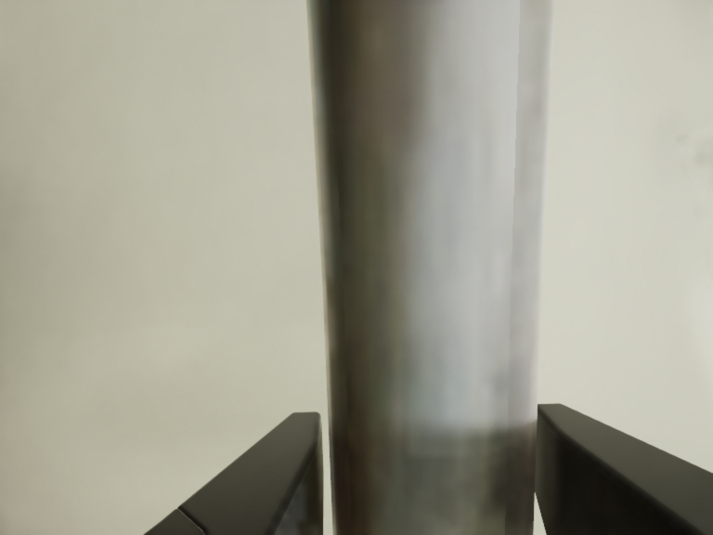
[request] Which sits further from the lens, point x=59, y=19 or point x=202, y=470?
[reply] Point x=202, y=470
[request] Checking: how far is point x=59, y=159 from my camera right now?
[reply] Approx. 22.5 cm
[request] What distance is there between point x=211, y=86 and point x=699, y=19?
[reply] Approx. 15.5 cm
